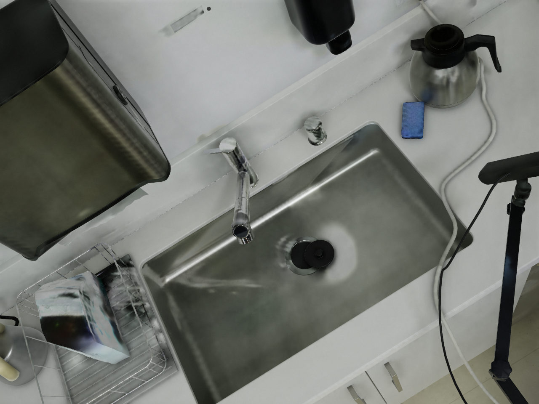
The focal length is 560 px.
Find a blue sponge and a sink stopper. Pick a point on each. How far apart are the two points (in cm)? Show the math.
Blue sponge: pixel (409, 110), depth ~ 141.8 cm
Sink stopper: pixel (325, 254), depth ~ 146.9 cm
Offset across the image ~ 42.3 cm
Depth offset = 146.9 - 141.8 = 5.1 cm
Distance = sqrt(offset across the image**2 + depth offset**2) = sqrt(42.3**2 + 5.1**2) = 42.6 cm
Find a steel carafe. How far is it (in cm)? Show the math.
Location: (438, 84)
Edges: (409, 75), (501, 68)
Size in pixels = sqrt((501 - 409)**2 + (75 - 68)**2) = 92 px
Physical size ~ 21.7 cm
Depth = focal length * physical size / size in pixels = 560 * 21.7 / 92 = 132.1 cm
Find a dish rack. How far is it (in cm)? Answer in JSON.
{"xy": [88, 381], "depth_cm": 133.8}
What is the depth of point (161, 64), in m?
1.157
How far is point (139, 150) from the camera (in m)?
1.017
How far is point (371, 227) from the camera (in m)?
1.481
